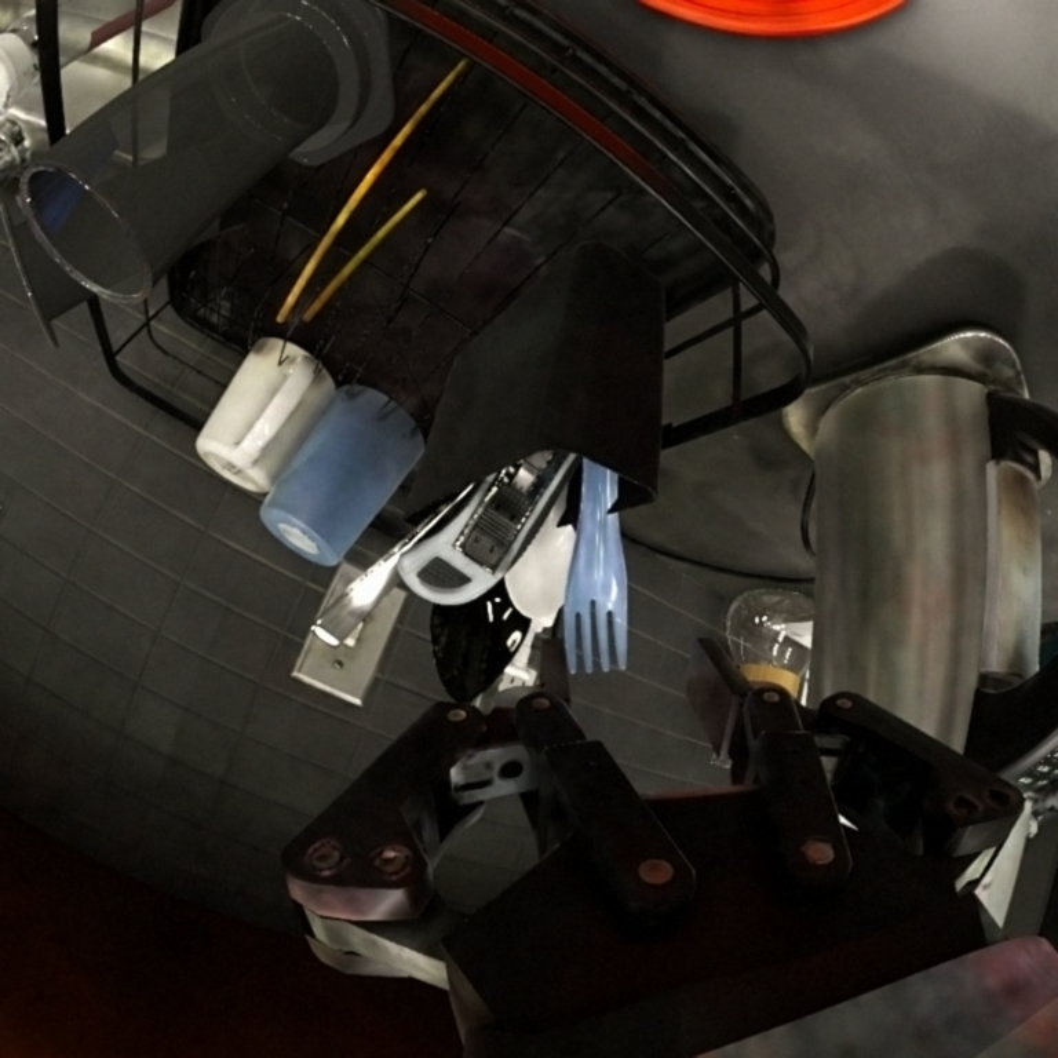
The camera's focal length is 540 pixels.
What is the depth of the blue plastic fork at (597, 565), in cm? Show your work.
True size ≈ 2.4 cm
Edge pixels: (569, 565), (625, 565)
Size in pixels = 625 − 569 = 56 px
Depth = focal length × true size / size in pixels = 540 × 2.4 / 56 = 23.1 cm
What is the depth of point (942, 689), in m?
0.171
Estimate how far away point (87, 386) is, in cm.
36.2
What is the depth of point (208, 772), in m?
0.361
